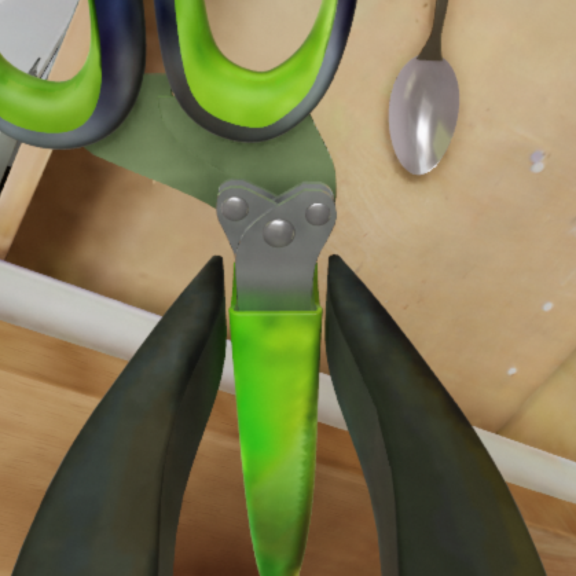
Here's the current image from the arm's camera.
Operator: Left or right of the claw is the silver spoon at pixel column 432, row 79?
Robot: right
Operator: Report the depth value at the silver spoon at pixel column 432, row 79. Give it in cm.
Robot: approx. 38.2 centimetres
